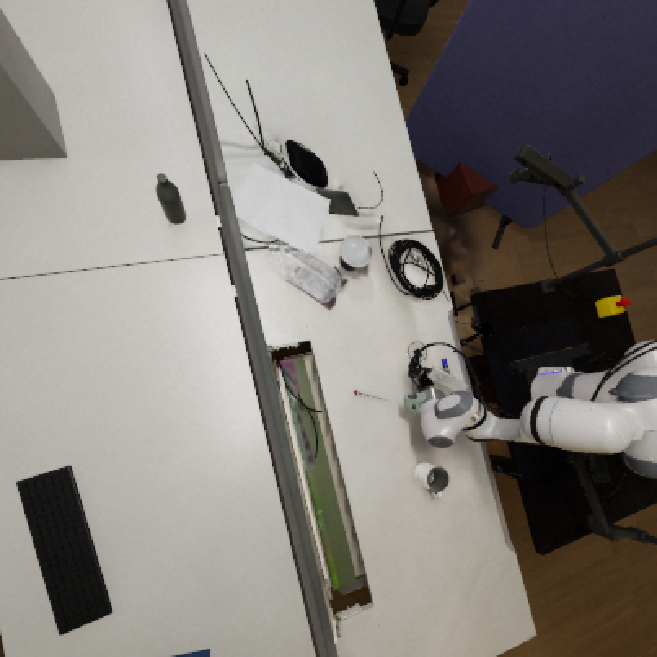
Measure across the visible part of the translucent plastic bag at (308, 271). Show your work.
Physical size ≈ 29.2 cm
Endpoints: (269, 244), (339, 293)
Size in pixels = √((339 − 269)² + (293 − 244)²) = 85 px
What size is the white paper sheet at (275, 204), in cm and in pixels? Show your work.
Physical size ≈ 33.2 cm
Endpoints: (236, 186), (324, 228)
Size in pixels = √((324 − 236)² + (228 − 186)²) = 98 px
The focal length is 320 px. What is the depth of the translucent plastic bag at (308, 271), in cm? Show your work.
Distance = focal length × physical size / size in pixels = 320 × 29.2 / 85 = 109.9 cm
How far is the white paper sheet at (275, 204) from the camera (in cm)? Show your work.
Distance = focal length × physical size / size in pixels = 320 × 33.2 / 98 = 108.4 cm
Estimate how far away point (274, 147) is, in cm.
114.7
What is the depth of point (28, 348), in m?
0.91
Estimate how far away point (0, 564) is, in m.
0.85
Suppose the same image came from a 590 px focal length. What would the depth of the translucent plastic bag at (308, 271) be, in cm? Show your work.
Distance = focal length × physical size / size in pixels = 590 × 29.2 / 85 = 202.7 cm
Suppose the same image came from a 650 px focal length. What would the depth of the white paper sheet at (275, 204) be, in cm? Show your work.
Distance = focal length × physical size / size in pixels = 650 × 33.2 / 98 = 220.2 cm
